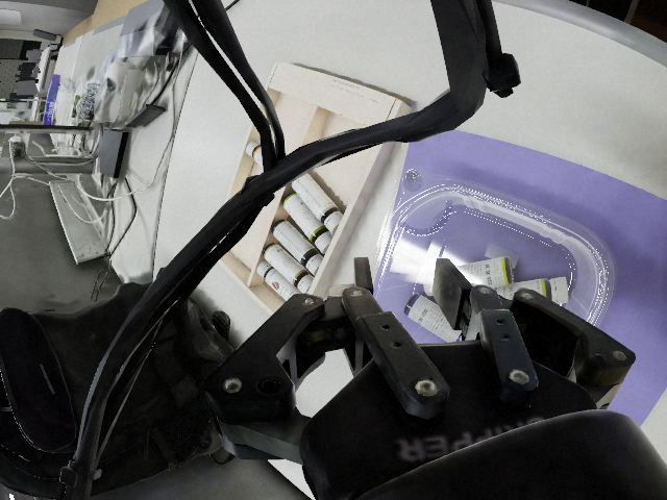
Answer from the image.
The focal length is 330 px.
Estimate how far from the lens the white-labeled bottle near (321, 207) is.
(A) 0.09 m (B) 0.14 m (C) 0.22 m (D) 0.33 m
D
From where the camera stands, is point (276, 499) or point (319, 150) closer?
(A) point (319, 150) (B) point (276, 499)
A
Seen from the camera, which is farther off, point (276, 405) or point (582, 165)?
(A) point (582, 165) (B) point (276, 405)
A
Is it point (15, 358) or point (394, 428) that's farther from the camera?
(A) point (394, 428) (B) point (15, 358)
B
How far is point (276, 405) located from the white-labeled bottle near (321, 207)?
(A) 1.06 m (B) 0.54 m (C) 0.14 m (D) 0.27 m
D
What's the camera depth reading for point (30, 394)?
(A) 0.49 m (B) 0.25 m (C) 0.13 m (D) 0.07 m
B
What's the spatial distance between point (582, 165) and point (319, 150)?
(A) 0.26 m (B) 0.41 m
A
